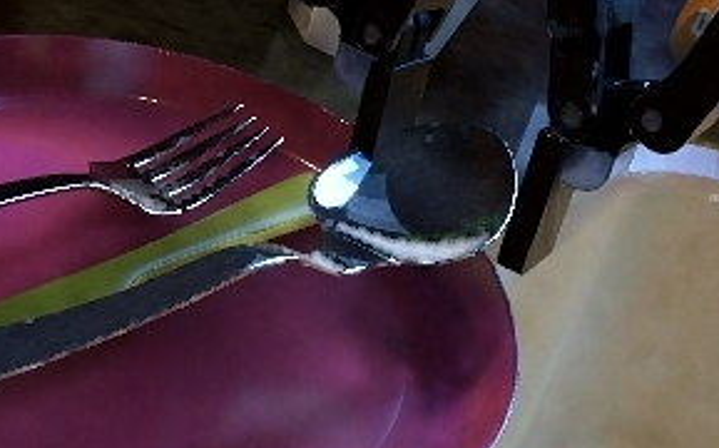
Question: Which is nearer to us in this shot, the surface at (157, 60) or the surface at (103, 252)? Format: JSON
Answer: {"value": "surface at (103, 252)"}

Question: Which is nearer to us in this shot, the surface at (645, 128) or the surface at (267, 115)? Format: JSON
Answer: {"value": "surface at (645, 128)"}

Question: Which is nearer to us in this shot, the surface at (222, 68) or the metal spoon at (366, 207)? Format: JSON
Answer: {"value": "metal spoon at (366, 207)"}

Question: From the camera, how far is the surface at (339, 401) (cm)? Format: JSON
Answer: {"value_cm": 29.3}

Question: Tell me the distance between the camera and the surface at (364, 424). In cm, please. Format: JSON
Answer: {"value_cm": 29.0}

